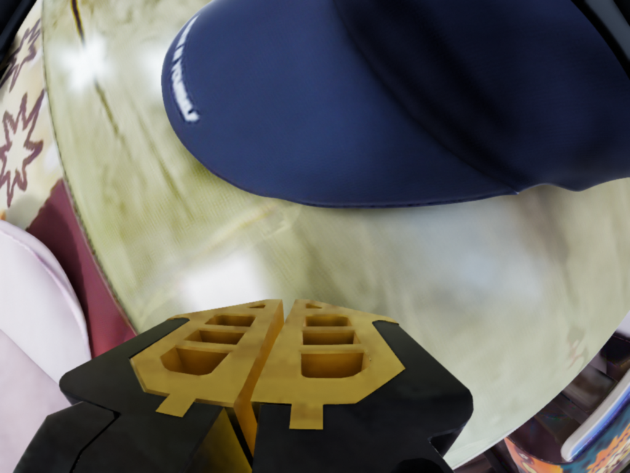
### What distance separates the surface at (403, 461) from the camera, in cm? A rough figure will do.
It's about 2 centimetres away.

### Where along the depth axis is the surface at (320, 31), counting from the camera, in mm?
The depth is 80 millimetres.

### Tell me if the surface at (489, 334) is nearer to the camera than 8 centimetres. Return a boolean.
false

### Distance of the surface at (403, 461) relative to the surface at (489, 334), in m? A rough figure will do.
That's roughly 0.14 metres.

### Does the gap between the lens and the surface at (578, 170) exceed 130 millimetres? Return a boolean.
false

